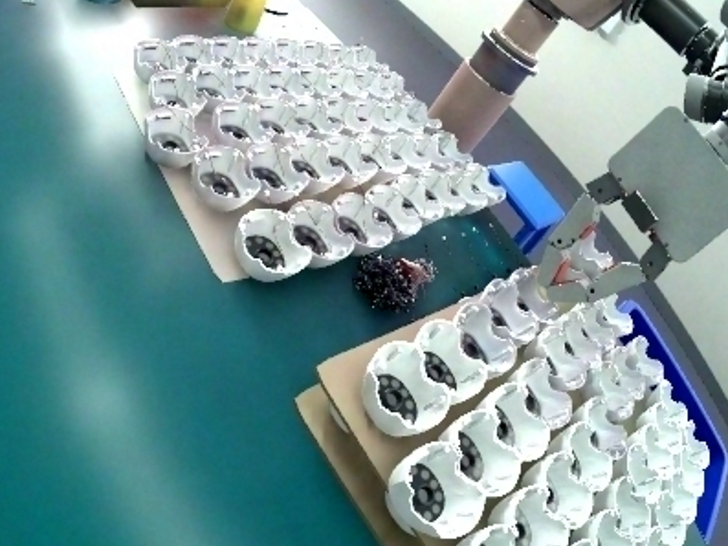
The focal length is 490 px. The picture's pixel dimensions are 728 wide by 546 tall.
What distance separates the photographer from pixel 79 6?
62.7cm

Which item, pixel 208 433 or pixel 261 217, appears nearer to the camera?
pixel 208 433

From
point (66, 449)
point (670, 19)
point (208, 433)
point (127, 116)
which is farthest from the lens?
point (670, 19)

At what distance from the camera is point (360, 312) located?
0.546 metres

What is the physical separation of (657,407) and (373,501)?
474mm

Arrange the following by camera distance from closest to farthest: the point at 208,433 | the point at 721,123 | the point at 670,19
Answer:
1. the point at 208,433
2. the point at 721,123
3. the point at 670,19

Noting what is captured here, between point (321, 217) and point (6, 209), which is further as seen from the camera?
point (321, 217)

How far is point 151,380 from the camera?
0.383m

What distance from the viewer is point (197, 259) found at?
478 mm

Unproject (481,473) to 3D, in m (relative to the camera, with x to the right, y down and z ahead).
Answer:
(0.114, 0.190, 0.431)

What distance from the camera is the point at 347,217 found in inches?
24.34

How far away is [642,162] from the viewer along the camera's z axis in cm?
47.4

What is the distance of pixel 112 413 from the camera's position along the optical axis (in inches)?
13.74

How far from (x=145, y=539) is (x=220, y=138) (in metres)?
0.456

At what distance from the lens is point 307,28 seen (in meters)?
0.925

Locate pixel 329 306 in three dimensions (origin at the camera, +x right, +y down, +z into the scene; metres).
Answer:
(-0.038, 0.037, 0.529)

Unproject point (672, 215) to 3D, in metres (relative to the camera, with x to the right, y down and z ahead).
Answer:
(0.336, -0.061, 0.457)

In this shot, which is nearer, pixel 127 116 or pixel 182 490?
pixel 182 490

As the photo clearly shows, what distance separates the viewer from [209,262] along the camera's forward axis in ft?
1.578

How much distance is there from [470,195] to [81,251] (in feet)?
1.925

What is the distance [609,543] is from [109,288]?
59.4 cm

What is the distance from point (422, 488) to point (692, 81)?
68.6 cm

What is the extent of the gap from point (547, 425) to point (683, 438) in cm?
34.5
